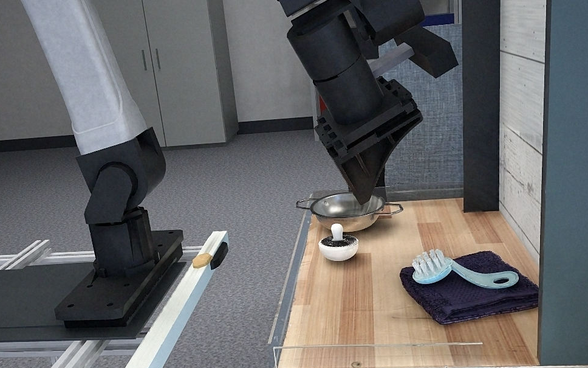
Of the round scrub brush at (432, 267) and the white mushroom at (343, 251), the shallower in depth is the round scrub brush.
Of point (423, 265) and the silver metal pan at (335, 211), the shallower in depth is point (423, 265).
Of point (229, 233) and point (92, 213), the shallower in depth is point (92, 213).
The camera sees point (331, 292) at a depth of 57 cm.
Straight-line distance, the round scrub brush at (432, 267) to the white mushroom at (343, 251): 12 cm.
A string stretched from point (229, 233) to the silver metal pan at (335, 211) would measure 170 cm.
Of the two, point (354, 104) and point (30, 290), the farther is point (30, 290).
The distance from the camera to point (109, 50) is 56 cm.
